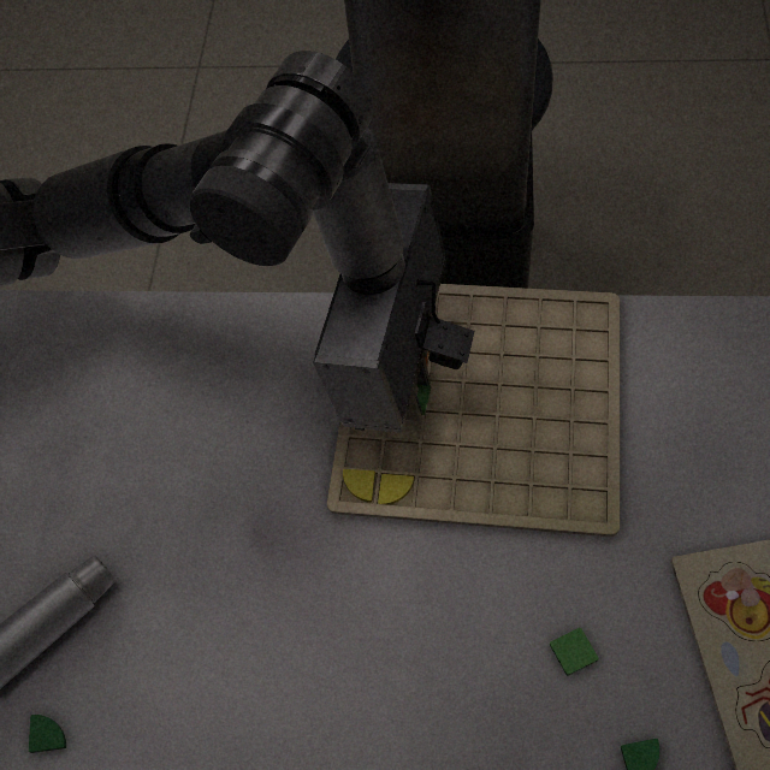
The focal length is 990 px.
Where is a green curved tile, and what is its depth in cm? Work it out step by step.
Pixel: (39, 740)
Edge pixels: (28, 733), (64, 733)
Size in the image = 64 - 28 = 36 px
Physical size ~ 2.6 cm
Distance = focal length * physical size / size in the image = 990 * 2.6 / 36 = 71.5 cm
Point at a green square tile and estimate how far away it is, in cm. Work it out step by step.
Pixel: (578, 653)
Edge pixels: (565, 634), (582, 668)
Size in the image = sqrt((582 - 565)**2 + (668 - 634)**2) = 38 px
Physical size ~ 2.6 cm
Distance = focal length * physical size / size in the image = 990 * 2.6 / 38 = 67.7 cm
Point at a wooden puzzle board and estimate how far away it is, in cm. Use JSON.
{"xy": [736, 662], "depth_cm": 68.4}
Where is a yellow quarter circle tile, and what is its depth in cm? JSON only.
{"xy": [363, 492], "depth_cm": 76.7}
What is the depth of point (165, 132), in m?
2.03
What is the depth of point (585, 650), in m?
0.70
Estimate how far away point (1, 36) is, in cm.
221.9
